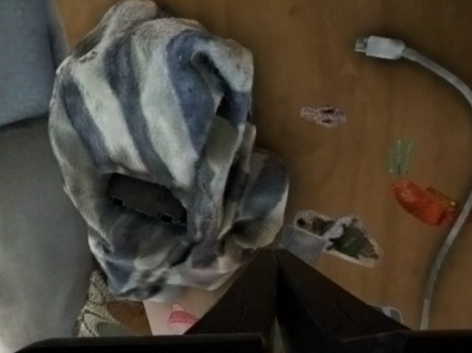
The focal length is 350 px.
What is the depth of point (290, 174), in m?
0.243
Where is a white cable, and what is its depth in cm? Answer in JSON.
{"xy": [393, 45], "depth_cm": 17.7}
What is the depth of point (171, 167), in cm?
20.8
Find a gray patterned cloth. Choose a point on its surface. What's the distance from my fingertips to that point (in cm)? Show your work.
Where the fingertips would meet: at (271, 264), depth: about 11.2 cm
Gray patterned cloth: at (140, 65), depth: about 18.8 cm
Ahead = object depth - fingertip depth = 18.8 - 11.2 = 7.6 cm
Right of the fingertips: about -6.6 cm
Down from the fingertips: about -9.4 cm
Total distance = sqrt(ahead^2 + right^2 + down^2) = sqrt(7.6^2 + (-6.6)^2 + (-9.4)^2) = 13.8 cm
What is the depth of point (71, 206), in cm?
116.8
